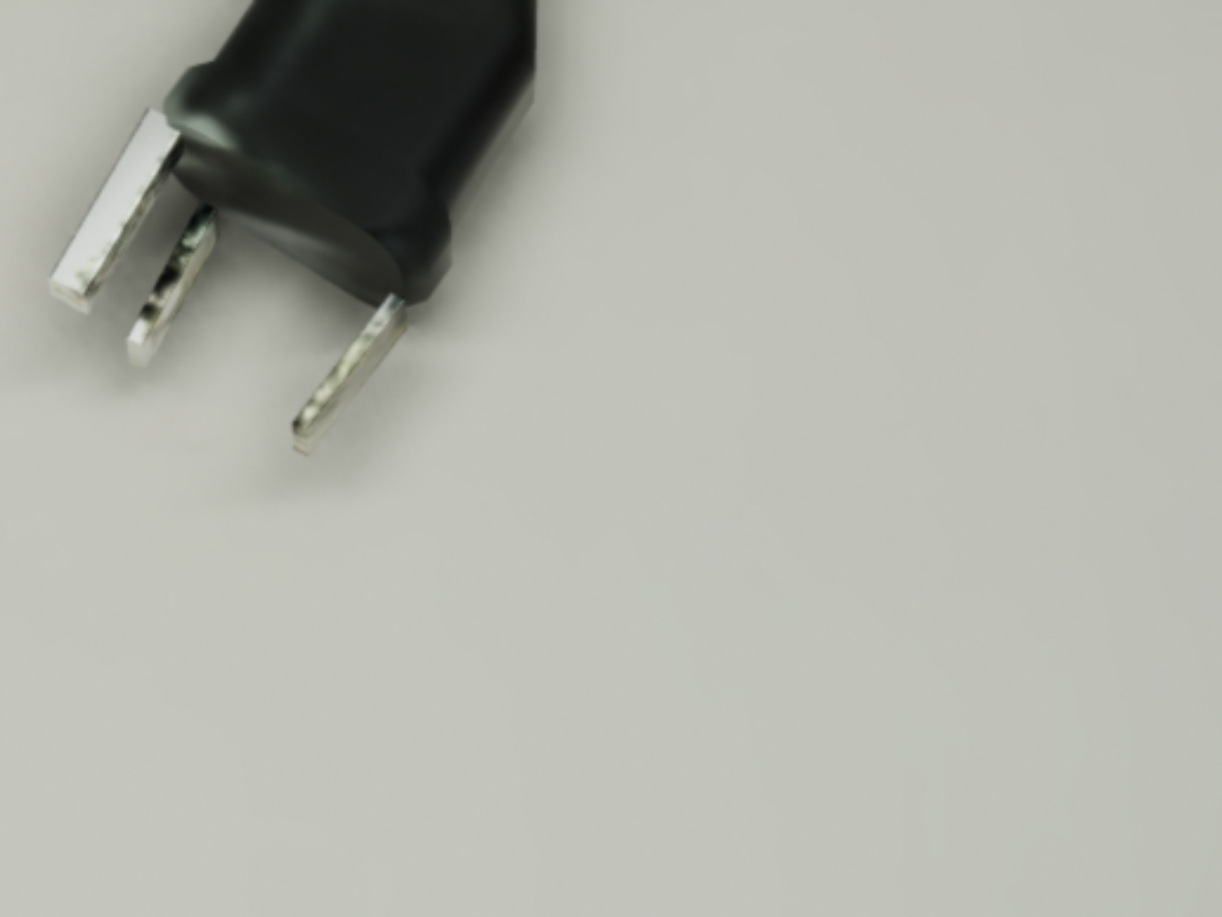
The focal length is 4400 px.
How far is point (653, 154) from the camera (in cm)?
43.6
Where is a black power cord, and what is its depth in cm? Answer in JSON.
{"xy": [258, 142], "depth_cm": 42.2}
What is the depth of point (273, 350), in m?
0.43
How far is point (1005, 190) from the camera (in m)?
0.43
